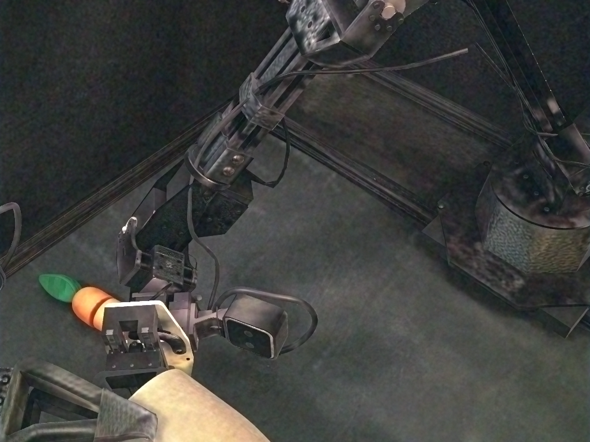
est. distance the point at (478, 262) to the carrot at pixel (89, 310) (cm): 41.3
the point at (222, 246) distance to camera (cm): 78.5
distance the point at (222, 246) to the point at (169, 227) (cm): 21.7
